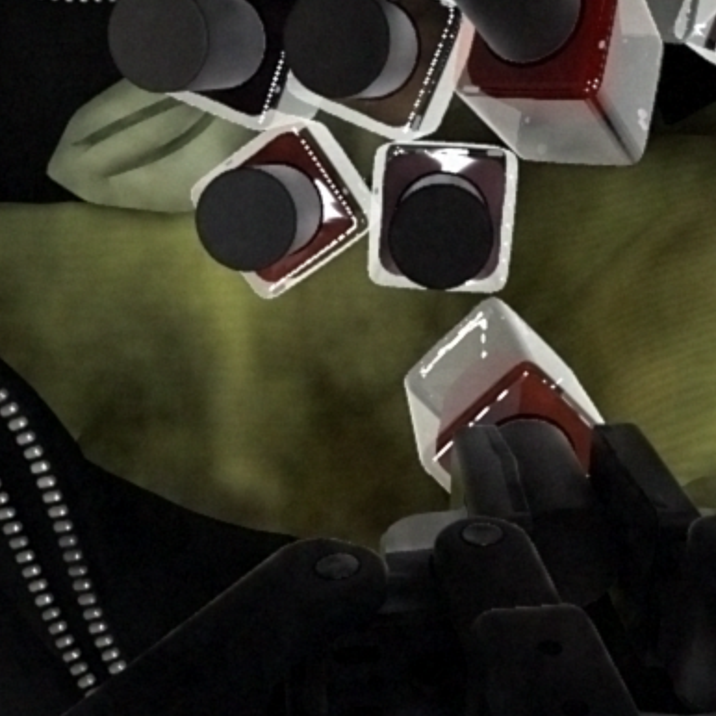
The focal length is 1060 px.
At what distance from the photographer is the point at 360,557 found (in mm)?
121

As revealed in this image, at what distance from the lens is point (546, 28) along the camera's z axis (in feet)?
0.577

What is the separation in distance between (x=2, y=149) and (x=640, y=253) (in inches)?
6.23

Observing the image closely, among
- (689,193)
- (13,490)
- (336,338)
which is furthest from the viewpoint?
(336,338)

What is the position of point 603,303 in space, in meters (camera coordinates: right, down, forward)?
(0.054, -0.012, 0.237)

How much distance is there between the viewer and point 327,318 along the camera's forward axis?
24.8 centimetres

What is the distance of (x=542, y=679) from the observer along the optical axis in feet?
0.304

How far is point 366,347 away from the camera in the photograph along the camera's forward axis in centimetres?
24.9

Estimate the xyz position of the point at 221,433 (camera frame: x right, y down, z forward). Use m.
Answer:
(-0.035, 0.019, 0.267)

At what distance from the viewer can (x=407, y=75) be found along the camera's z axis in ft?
0.642

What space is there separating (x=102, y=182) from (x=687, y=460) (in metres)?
0.143

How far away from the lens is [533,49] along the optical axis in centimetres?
18.0

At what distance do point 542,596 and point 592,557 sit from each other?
41mm

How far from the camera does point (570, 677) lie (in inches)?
3.64

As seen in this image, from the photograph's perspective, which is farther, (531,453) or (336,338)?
(336,338)

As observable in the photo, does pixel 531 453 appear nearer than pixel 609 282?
Yes

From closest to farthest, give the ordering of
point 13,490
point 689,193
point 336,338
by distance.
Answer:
point 13,490, point 689,193, point 336,338

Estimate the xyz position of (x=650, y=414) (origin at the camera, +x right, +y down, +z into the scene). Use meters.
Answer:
(0.060, 0.012, 0.218)

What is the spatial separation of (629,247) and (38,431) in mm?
137

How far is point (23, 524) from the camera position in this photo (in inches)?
6.07

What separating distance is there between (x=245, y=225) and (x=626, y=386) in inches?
3.69

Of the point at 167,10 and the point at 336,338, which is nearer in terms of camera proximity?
the point at 167,10
